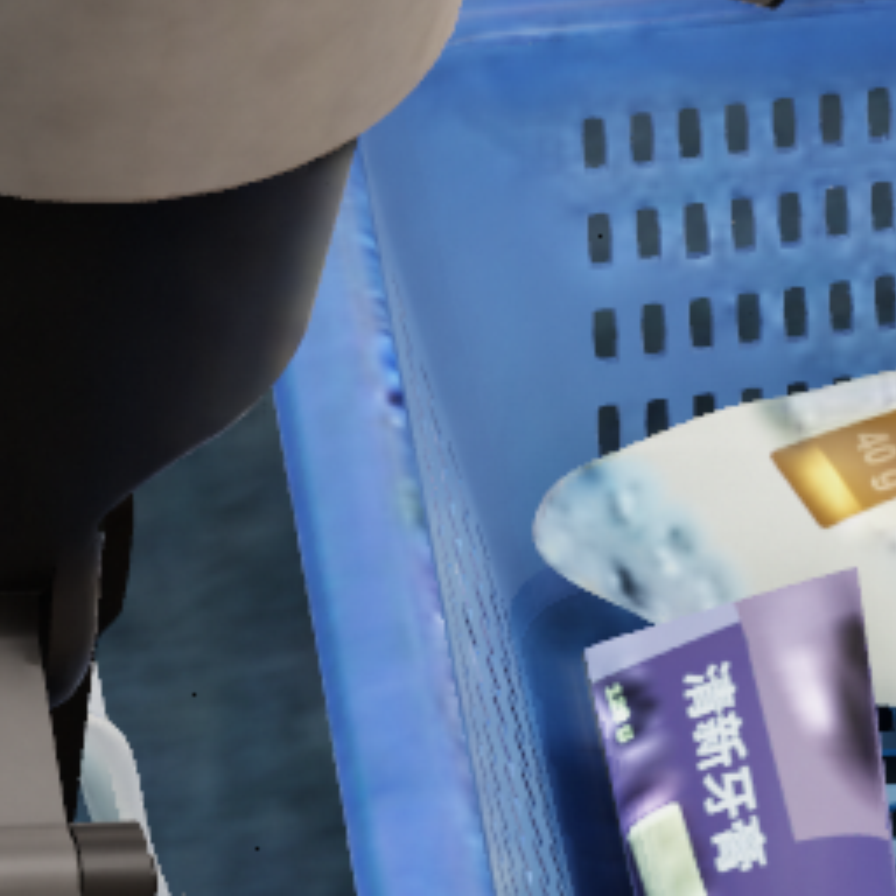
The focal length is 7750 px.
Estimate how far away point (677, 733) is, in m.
1.135
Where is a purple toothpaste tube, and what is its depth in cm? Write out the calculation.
Pixel: (792, 750)
Endpoints: (609, 765), (878, 730)
Size in the image = √((878 − 609)² + (765 − 730)²) = 271 px
Real size ≈ 4.0 cm
Depth = focal length × real size ÷ size in the image = 7750 × 4.0 ÷ 271 = 114.4 cm
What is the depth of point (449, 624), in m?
1.065
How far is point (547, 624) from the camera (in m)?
1.199
